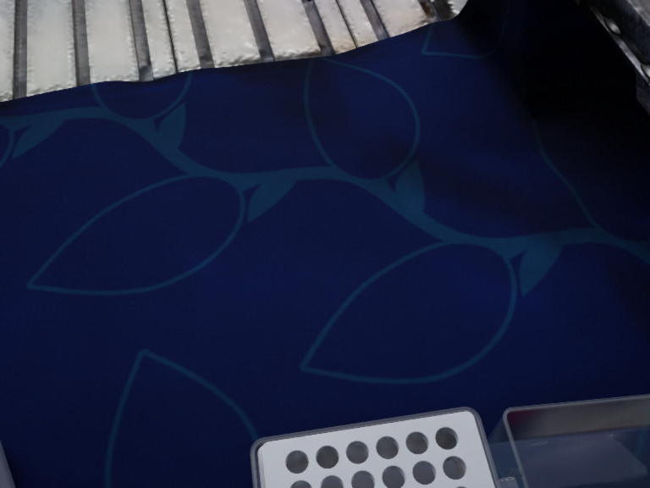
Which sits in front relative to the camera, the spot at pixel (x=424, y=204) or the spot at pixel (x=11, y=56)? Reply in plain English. Pretty sure it's the spot at pixel (x=424, y=204).
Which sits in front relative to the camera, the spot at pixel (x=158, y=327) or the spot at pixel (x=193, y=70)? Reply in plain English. Pretty sure it's the spot at pixel (x=158, y=327).
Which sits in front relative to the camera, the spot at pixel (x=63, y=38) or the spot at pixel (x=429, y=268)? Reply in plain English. Pretty sure it's the spot at pixel (x=429, y=268).
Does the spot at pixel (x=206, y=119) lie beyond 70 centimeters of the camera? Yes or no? No.
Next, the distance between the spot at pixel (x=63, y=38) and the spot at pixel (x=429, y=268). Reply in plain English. approx 30.2 centimeters
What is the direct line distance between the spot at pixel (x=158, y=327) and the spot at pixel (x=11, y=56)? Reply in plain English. Best guess: 24.4 centimeters.
